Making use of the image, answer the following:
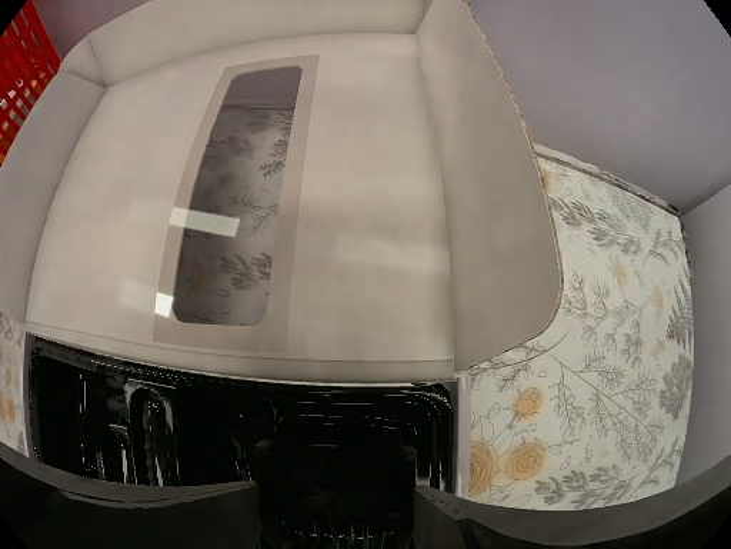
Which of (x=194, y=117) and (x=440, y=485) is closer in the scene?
(x=440, y=485)

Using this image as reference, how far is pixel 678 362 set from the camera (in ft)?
0.507

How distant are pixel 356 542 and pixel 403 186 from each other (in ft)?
0.501

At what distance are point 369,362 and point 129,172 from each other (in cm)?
16.5

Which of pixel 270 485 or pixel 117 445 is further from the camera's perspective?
pixel 117 445

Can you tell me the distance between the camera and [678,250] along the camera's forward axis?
0.185 metres

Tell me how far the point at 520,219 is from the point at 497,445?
0.145 meters

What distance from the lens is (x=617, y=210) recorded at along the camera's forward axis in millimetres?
194

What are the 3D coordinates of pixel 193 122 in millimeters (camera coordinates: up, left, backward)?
(86, 98, -136)

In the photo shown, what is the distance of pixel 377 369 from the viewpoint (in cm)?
10.3

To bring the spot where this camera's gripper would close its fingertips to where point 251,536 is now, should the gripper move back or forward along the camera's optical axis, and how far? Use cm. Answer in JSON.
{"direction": "back", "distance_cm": 1.6}

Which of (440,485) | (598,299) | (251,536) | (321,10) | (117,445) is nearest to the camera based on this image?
(251,536)

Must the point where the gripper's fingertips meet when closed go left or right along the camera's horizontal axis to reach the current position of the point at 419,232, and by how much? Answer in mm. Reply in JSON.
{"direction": "right", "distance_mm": 31}

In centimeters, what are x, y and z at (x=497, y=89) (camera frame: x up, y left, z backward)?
(6.0, -4.3, -7.8)

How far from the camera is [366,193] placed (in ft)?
0.400

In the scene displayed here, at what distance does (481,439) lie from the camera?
149 mm

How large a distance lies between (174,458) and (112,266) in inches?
3.81

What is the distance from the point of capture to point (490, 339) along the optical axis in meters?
0.083

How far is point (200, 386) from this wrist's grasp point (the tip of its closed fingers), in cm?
6.9

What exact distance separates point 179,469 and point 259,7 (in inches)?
10.58

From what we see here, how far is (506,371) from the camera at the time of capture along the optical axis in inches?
6.33

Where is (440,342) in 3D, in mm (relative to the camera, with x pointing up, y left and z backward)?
(-25, -27, -106)

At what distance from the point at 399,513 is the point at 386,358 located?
5.4 centimetres

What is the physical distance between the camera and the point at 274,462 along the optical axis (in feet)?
0.244

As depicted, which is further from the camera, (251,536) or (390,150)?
(390,150)

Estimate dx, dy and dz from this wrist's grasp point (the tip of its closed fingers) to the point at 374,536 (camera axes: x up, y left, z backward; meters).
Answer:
(-0.044, -0.013, -0.015)

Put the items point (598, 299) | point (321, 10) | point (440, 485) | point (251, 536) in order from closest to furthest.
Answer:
1. point (251, 536)
2. point (440, 485)
3. point (321, 10)
4. point (598, 299)
